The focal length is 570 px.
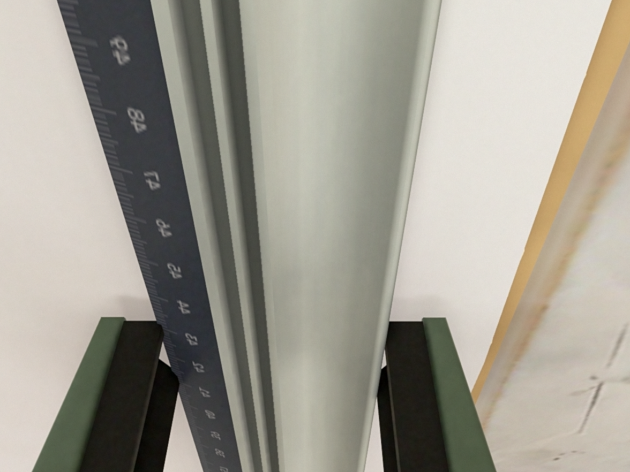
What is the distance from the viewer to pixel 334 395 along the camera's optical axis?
0.123 meters

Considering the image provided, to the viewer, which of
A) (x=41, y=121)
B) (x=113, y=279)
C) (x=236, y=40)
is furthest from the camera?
(x=113, y=279)

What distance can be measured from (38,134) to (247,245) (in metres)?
0.036

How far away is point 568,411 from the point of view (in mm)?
166

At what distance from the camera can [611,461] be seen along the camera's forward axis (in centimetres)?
19.0

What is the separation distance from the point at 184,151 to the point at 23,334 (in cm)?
7.7

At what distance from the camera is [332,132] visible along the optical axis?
76mm

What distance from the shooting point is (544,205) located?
0.105 metres

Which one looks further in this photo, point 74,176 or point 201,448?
point 201,448

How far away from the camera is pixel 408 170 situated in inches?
3.05

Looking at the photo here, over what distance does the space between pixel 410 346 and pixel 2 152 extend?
0.077 metres

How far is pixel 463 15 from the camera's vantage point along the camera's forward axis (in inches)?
2.94

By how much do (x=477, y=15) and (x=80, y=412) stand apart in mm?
86

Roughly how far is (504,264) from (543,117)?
0.107ft

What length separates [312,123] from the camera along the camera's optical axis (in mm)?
74

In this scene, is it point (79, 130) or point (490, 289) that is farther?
point (490, 289)

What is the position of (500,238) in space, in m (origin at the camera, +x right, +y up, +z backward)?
(0.034, -0.001, -0.104)

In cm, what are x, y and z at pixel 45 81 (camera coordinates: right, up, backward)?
(-3.9, 2.2, -8.1)

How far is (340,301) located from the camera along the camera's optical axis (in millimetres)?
101

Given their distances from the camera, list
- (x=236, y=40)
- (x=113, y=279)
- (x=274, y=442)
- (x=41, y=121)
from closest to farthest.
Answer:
1. (x=236, y=40)
2. (x=41, y=121)
3. (x=113, y=279)
4. (x=274, y=442)

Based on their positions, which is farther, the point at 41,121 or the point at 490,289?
the point at 490,289

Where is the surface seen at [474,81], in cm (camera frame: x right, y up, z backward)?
(2.3, 2.2, -8.1)

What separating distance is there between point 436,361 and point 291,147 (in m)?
0.050
